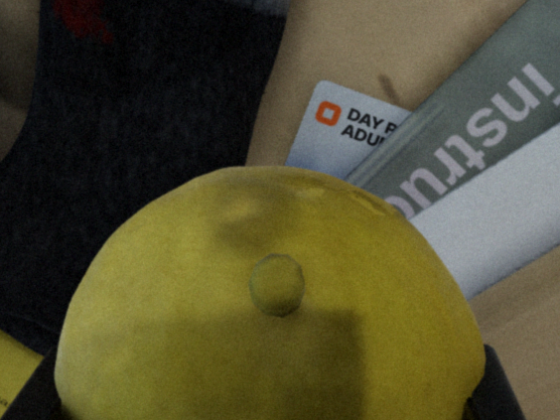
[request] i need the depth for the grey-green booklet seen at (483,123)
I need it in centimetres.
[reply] 29
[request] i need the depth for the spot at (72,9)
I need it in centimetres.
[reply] 27
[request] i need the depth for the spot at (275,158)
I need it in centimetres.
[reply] 31
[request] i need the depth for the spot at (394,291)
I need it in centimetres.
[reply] 12
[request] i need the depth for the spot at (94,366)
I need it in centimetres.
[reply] 12
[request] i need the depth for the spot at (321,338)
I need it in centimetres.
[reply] 11
